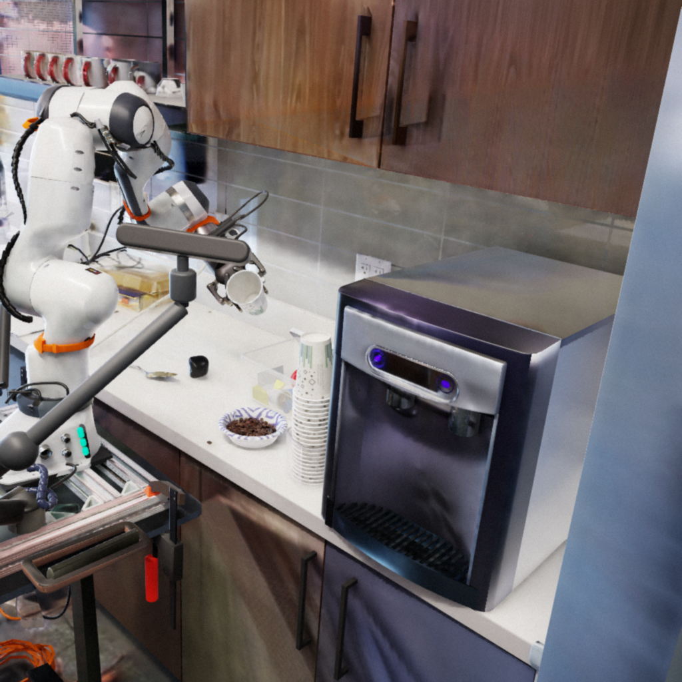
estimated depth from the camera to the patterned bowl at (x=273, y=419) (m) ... 1.6
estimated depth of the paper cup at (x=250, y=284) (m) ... 1.7
